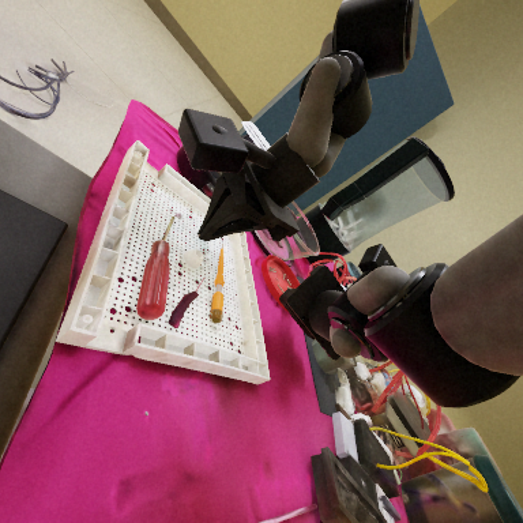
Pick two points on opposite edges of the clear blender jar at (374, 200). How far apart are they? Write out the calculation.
Physical size ≈ 13.9 cm
Edge pixels: (360, 175), (389, 227)
Size in the image = sqrt((389 - 360)^2 + (227 - 175)^2) = 60 px
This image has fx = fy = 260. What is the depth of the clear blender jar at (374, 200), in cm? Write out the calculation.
Distance from the camera = focal length * physical size / size in the image = 260 * 13.9 / 60 = 60.2 cm
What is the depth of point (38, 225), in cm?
28.3
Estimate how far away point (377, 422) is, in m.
0.421
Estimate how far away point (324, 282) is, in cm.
31.1
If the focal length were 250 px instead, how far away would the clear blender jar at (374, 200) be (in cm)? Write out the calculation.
Distance from the camera = focal length * physical size / size in the image = 250 * 13.9 / 60 = 57.9 cm
